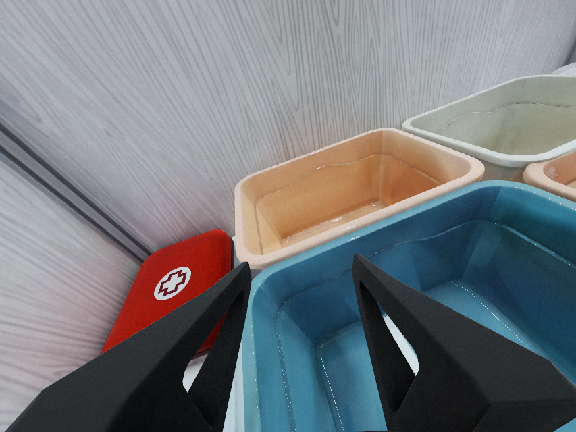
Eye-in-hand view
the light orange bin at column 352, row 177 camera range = 42.5 centimetres
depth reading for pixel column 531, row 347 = 20.6 centimetres
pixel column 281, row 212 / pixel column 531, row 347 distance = 40.9 centimetres
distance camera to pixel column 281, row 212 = 43.9 centimetres
